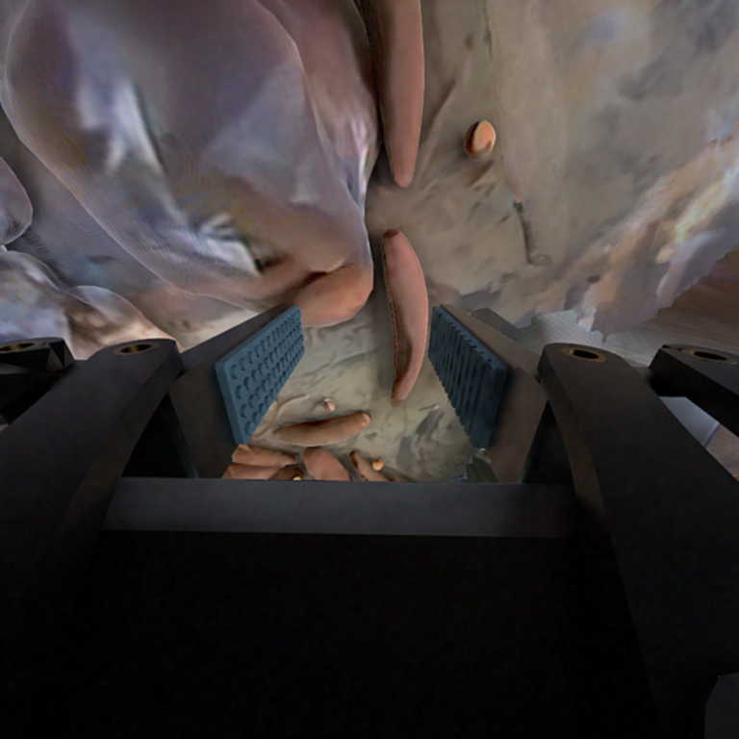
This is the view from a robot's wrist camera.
**From where this photo was taken, how far away is point (17, 308)? [cm] Roughly is fine.**
17

**Depth-wise, point (89, 194) or point (607, 303): which comes first?**
point (89, 194)

**For this image, is point (649, 27) less than 7cm away from the camera?**
No.

**Find the depth of the sweet potato @ (396, 87). [cm] Roughly is fine.**
12

**How long would a straight line from point (102, 187) to the sweet potato @ (396, 87) be? [cm] Roughly is fine.**
14

